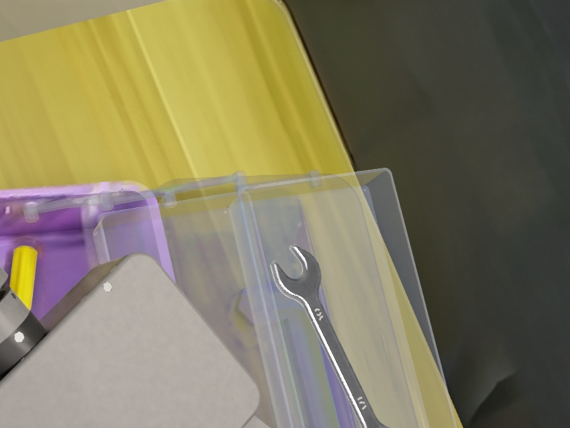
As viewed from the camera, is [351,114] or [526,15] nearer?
[526,15]

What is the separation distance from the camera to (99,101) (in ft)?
3.53

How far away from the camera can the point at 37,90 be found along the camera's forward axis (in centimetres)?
105.6

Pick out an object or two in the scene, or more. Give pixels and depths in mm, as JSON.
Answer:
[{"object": "dark grey open-end wrench", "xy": [337, 355], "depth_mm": 988}]

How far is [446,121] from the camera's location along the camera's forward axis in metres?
1.07

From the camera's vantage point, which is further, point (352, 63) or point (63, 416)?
point (352, 63)

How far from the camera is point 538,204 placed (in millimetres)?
1014

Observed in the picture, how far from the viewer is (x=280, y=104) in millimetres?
1151

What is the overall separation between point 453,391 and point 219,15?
0.34m

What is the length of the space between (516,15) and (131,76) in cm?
29.1

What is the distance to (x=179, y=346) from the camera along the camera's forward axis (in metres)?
0.80

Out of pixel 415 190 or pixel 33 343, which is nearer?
pixel 33 343

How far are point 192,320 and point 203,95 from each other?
0.35 meters

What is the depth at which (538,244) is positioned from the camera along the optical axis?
102.6 cm

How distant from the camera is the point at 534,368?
1.07m

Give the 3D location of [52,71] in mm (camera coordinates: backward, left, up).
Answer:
(-1066, 167, 102)

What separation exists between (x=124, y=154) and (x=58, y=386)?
0.35 meters

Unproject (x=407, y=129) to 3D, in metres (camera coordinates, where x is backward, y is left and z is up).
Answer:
(-1.106, -0.091, 0.063)
